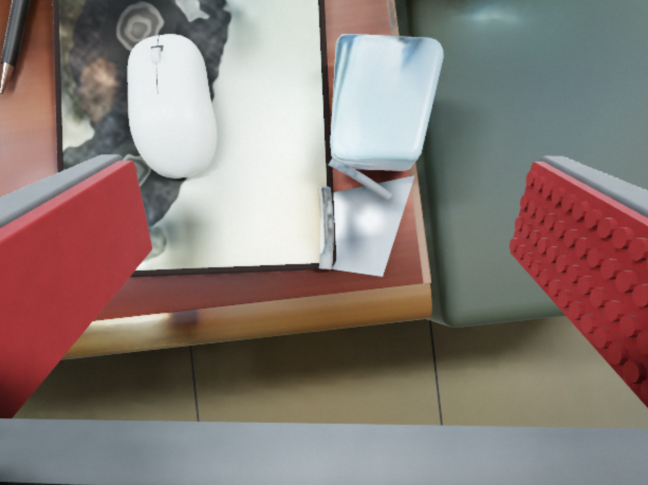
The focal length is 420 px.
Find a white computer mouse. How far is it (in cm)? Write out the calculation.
Location: (182, 130)
Edge pixels: (156, 36), (182, 177)
Span in the image = √((182 − 156)² + (177 − 36)²) = 143 px
Physical span ≈ 10.1 cm
Depth = focal length × physical span / span in the image = 420 × 10.1 / 143 = 29.7 cm
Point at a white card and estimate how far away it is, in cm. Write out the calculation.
Location: (362, 217)
Edge pixels: (335, 217), (398, 226)
Span in the image = √((398 − 335)² + (226 − 217)²) = 64 px
Physical span ≈ 4.8 cm
Depth = focal length × physical span / span in the image = 420 × 4.8 / 64 = 31.5 cm
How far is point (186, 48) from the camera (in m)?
0.30
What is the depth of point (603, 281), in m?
0.07
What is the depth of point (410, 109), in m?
0.28
